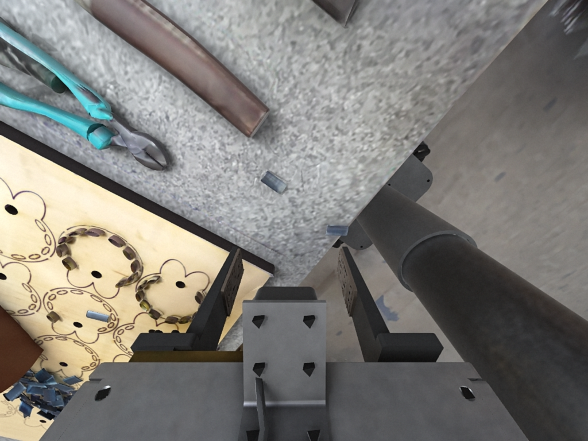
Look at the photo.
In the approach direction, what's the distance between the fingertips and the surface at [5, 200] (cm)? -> approx. 4.1 cm
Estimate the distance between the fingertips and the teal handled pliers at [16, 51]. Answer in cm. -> approx. 25.8 cm
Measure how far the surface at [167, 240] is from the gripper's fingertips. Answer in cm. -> approx. 13.3 cm
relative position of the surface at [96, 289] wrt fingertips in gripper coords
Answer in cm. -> left by 22.3 cm, down by 7.1 cm, forward by 3.6 cm
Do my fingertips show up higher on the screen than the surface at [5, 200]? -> no
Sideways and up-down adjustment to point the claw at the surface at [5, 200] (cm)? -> left by 26.3 cm, up by 3.6 cm
